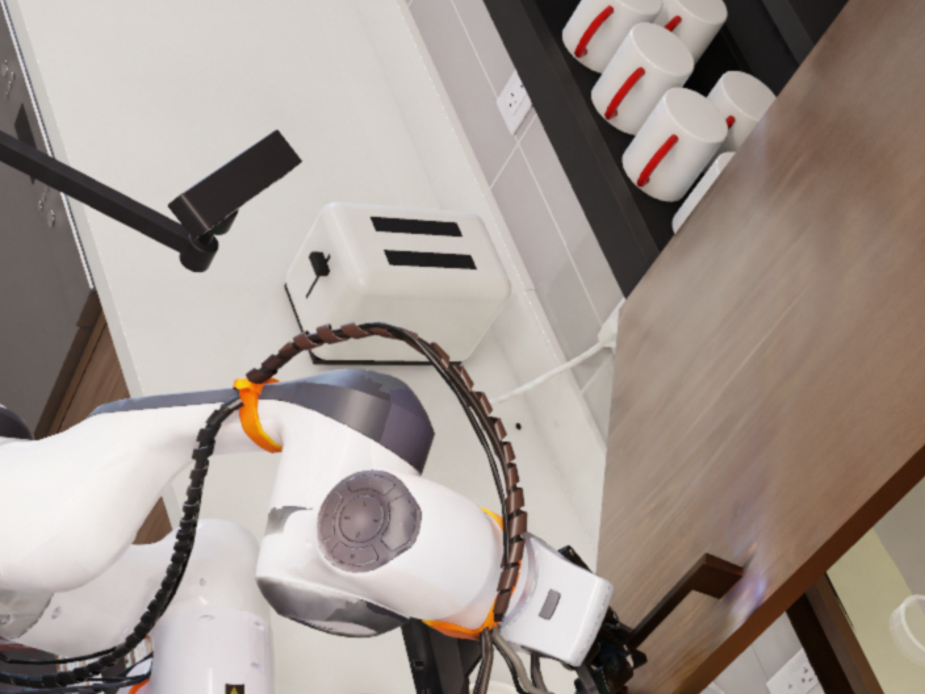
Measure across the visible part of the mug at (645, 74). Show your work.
Physical size ≈ 12.2 cm
Endpoints: (612, 125), (672, 34)
Apparent size = √((672 − 612)² + (125 − 34)²) = 109 px
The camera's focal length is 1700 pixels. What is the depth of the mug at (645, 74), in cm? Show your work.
Depth = focal length × physical size / apparent size = 1700 × 12.2 / 109 = 190.3 cm
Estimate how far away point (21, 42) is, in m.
2.488
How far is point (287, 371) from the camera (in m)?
2.350
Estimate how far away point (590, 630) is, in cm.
116.5
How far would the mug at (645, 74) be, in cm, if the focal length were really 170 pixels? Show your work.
Depth = focal length × physical size / apparent size = 170 × 12.2 / 109 = 19.0 cm
